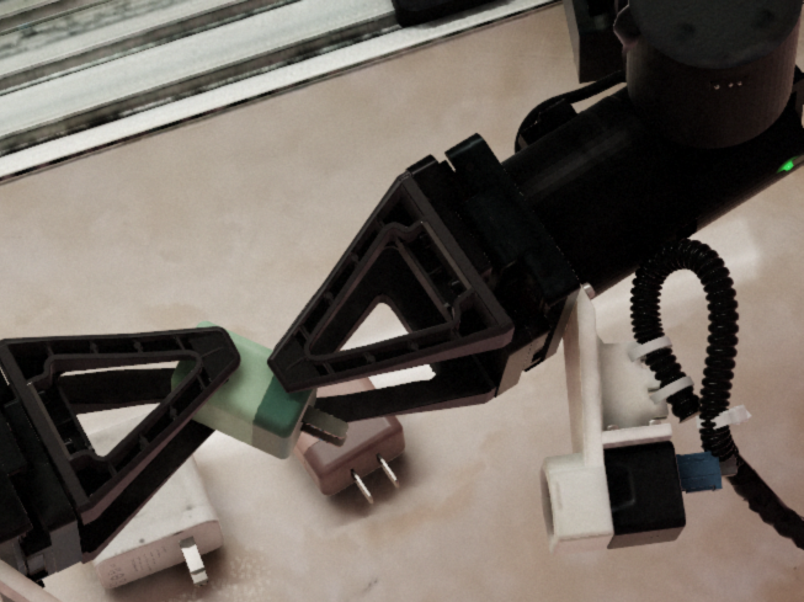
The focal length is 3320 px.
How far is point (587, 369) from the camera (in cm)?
113.8
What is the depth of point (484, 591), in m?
1.357
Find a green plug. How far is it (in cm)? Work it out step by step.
Location: (269, 406)
Edges: (226, 382), (347, 436)
Size in the image = √((347 - 226)² + (436 - 382)²) = 133 px
Real size ≈ 4.6 cm
Depth = focal length × real size / size in the image = 3320 × 4.6 / 133 = 114.8 cm
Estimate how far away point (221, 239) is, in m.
1.438
